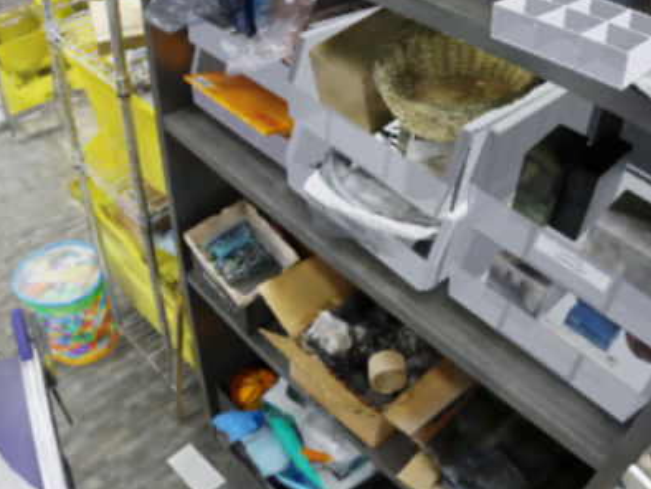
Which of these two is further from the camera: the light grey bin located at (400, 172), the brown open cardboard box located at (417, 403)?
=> the brown open cardboard box
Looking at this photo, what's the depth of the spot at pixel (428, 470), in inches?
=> 36.4 inches
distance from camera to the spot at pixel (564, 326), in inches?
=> 27.3 inches
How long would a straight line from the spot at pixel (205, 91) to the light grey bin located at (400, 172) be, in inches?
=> 16.8 inches
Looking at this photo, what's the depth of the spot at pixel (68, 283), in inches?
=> 74.7 inches
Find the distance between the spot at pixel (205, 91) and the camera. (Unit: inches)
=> 39.2 inches
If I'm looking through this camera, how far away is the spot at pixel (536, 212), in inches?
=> 27.2 inches
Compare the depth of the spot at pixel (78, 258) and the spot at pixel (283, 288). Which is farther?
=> the spot at pixel (78, 258)
